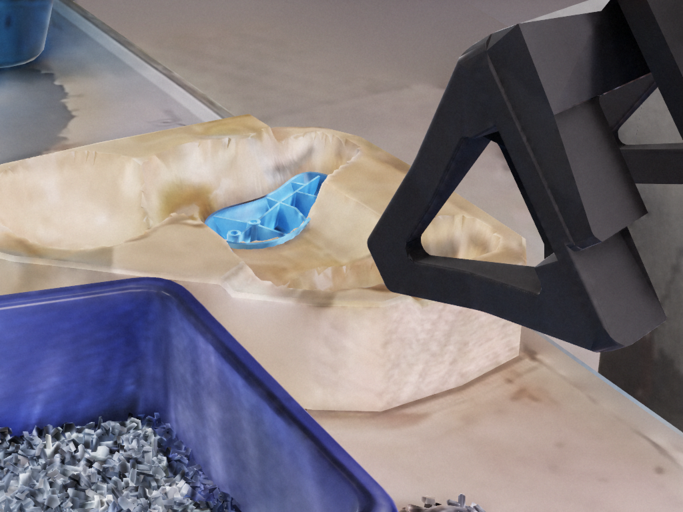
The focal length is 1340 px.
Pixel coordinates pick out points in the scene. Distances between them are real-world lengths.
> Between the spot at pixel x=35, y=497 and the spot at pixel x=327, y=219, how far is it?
roughly 181 mm
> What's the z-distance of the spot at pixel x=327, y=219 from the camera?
roughly 523 mm
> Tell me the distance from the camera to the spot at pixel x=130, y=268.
roughly 448 mm
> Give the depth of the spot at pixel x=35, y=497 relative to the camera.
roughly 387 mm
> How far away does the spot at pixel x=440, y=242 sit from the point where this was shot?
roughly 506 mm
